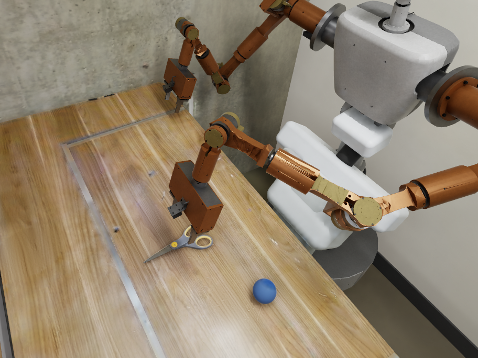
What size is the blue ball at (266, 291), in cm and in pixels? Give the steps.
Physical size ≈ 5.7 cm
Edge pixels: (252, 291), (276, 291)
Size in the image = 276 - 252 = 24 px
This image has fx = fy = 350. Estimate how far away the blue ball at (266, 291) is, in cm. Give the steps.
Distance from the camera = focal length * physical size / size in the image = 350 * 5.7 / 24 = 83.1 cm
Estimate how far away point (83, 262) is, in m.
0.907
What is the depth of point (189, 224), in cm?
101.1
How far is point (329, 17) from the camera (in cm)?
109.8
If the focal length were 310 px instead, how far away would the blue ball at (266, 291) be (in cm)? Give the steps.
Distance from the camera = focal length * physical size / size in the image = 310 * 5.7 / 24 = 73.6 cm
